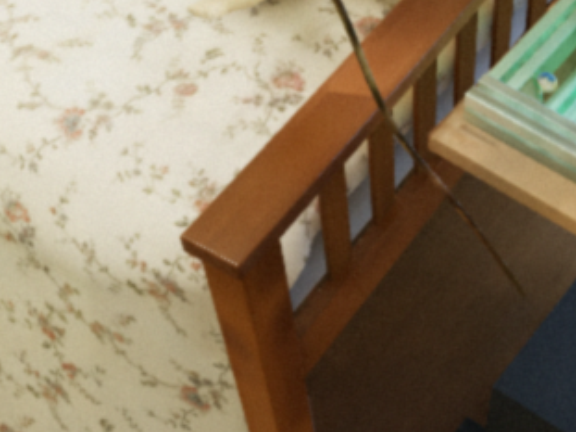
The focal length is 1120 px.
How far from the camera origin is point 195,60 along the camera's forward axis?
125.2 centimetres

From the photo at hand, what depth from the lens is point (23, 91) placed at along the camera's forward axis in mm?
1243

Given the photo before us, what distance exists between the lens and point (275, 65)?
1.233m

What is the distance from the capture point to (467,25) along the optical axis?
123.6 cm

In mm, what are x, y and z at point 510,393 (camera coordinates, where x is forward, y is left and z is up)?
(1562, -316, -255)

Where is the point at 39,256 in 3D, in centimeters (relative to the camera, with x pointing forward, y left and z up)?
(125.4, 25.9, -4.5)

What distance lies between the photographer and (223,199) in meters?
0.993

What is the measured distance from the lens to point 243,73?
123.0 centimetres

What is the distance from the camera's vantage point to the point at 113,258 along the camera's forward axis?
118.3 cm

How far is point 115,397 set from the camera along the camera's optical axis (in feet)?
4.426

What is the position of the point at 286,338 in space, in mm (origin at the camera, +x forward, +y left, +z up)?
(1115, 0, -121)

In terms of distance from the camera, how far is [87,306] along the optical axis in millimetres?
1255
